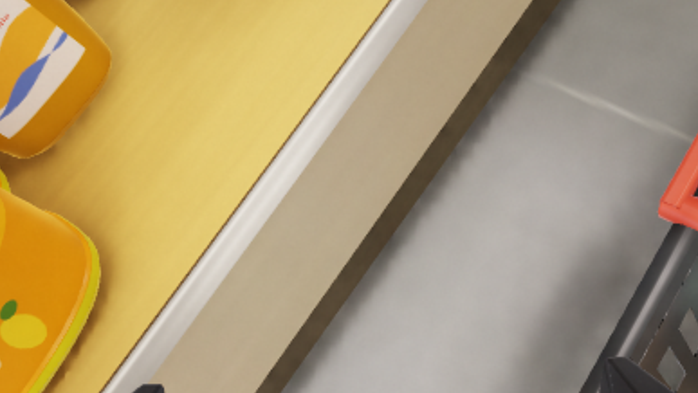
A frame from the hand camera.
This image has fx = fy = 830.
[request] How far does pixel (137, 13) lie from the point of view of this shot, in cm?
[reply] 44.0 centimetres from the camera.
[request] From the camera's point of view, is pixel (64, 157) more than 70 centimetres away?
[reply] nope
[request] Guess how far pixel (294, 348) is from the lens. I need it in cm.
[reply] Approximately 48.6 centimetres.
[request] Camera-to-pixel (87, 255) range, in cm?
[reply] The camera is 36.1 centimetres from pixel (87, 255).
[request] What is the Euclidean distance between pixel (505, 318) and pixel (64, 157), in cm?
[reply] Estimated: 24.8 centimetres.
